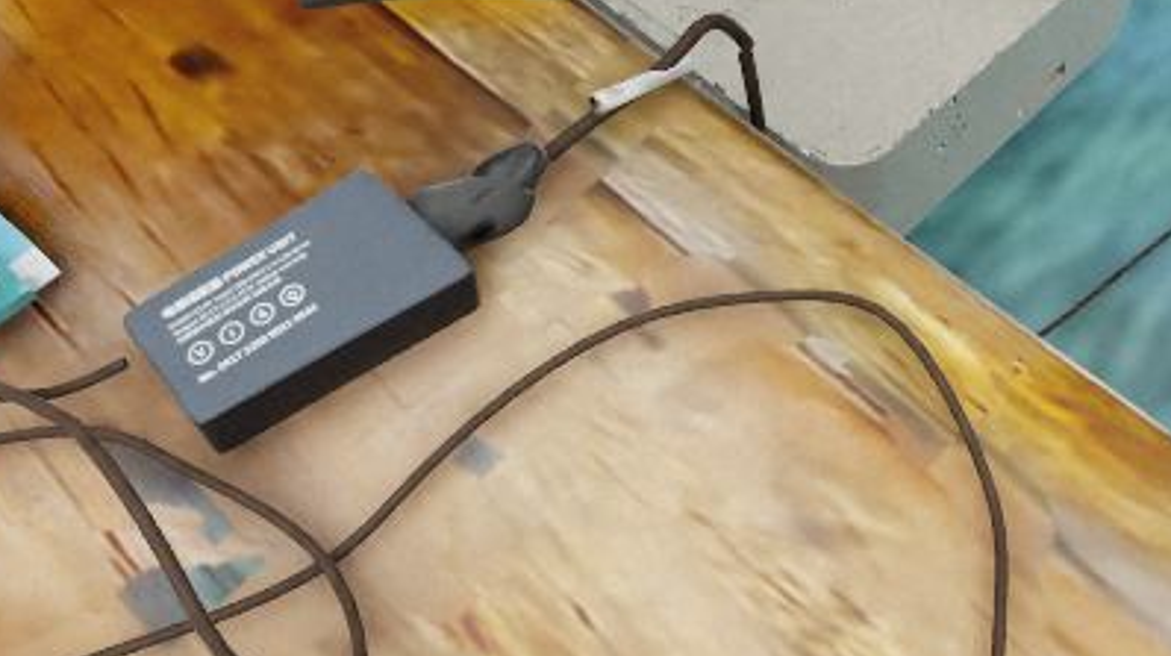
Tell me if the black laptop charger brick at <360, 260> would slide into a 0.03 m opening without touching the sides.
No
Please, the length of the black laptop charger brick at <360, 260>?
0.136 m
